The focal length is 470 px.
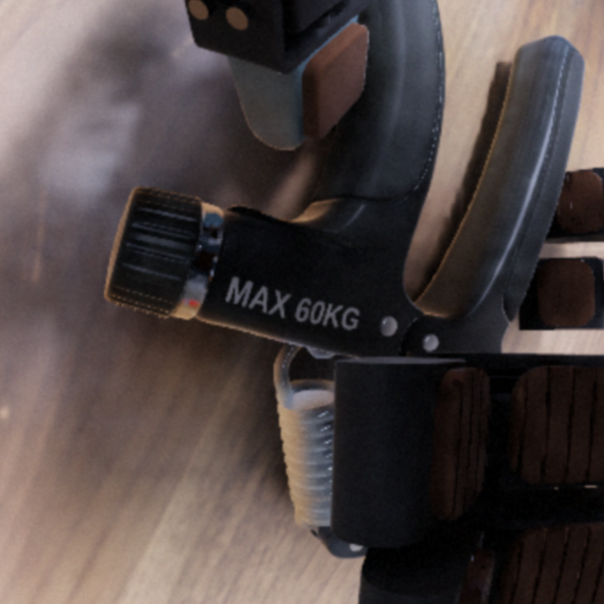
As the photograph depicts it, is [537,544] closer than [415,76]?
Yes

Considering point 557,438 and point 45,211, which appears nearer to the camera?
point 557,438

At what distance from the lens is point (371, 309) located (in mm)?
90

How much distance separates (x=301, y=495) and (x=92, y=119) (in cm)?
9.3

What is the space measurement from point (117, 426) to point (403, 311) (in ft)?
0.220

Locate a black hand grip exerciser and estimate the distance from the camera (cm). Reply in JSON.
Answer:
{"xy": [251, 272], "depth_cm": 7.9}

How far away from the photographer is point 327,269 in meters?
0.085

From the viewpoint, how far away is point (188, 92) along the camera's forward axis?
0.323 feet

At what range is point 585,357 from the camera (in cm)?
6.3

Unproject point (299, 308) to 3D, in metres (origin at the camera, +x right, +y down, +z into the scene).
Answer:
(0.000, 0.001, 0.083)

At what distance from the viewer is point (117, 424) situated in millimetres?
98

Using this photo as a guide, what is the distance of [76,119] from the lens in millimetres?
90

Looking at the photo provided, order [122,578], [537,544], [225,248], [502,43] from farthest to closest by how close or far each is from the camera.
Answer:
[502,43] → [122,578] → [225,248] → [537,544]

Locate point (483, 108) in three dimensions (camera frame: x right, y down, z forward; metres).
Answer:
(0.055, -0.060, 0.130)

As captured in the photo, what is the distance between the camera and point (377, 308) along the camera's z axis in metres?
0.090

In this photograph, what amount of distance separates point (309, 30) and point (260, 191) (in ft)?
0.142

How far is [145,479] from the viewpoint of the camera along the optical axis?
0.101 meters

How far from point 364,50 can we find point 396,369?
6.4 centimetres
